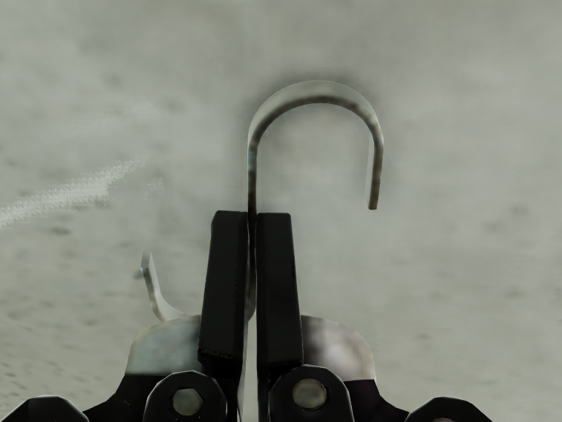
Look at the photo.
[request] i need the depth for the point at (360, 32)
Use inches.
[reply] It's roughly 4.2 in from the lens.
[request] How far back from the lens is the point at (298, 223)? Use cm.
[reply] It's about 13.9 cm away.
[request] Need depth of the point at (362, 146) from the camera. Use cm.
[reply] Close to 12.4 cm.
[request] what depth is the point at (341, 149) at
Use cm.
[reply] Maybe 12.5 cm.
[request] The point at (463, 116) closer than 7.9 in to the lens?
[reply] yes
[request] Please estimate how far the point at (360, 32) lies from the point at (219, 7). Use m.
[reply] 0.027 m or so.
